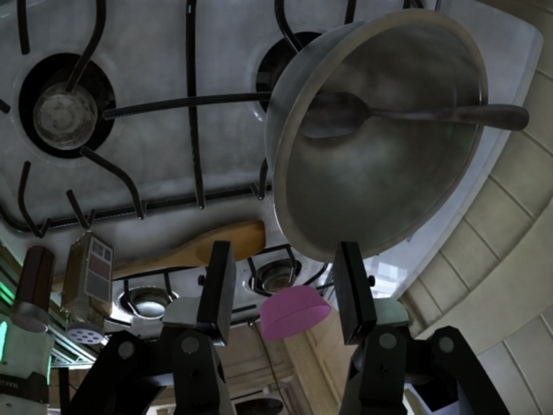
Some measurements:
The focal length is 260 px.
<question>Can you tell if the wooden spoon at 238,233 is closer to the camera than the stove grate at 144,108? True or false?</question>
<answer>false</answer>
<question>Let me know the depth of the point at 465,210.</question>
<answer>Looks like 0.278 meters.</answer>
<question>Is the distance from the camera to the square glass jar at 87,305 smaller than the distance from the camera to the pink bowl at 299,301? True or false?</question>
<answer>true</answer>
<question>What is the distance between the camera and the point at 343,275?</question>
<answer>Its depth is about 0.092 meters.</answer>
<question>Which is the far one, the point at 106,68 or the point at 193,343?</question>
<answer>That's the point at 106,68.</answer>
